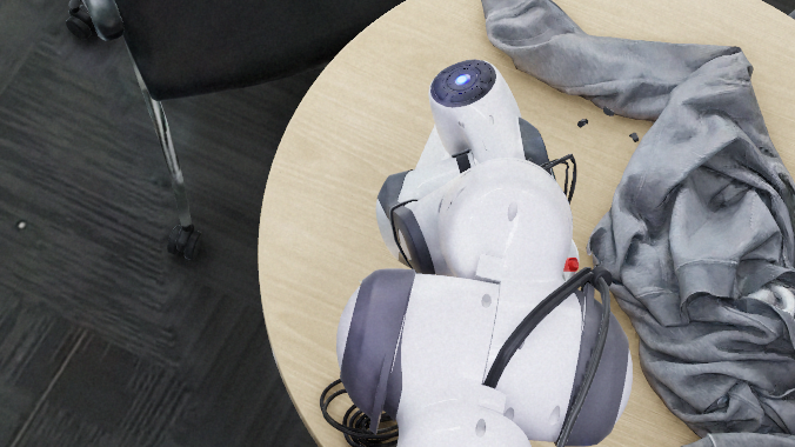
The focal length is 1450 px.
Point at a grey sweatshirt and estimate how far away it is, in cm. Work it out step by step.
Pixel: (719, 193)
Opposite edges: (592, 256), (785, 168)
Size in the image = √((785 - 592)² + (256 - 168)²) = 212 px
Real size ≈ 28.9 cm
Distance from the camera = focal length × real size / size in the image = 1450 × 28.9 / 212 = 197.7 cm
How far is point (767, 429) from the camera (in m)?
1.779
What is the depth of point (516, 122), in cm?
145.7
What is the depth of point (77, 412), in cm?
248.9
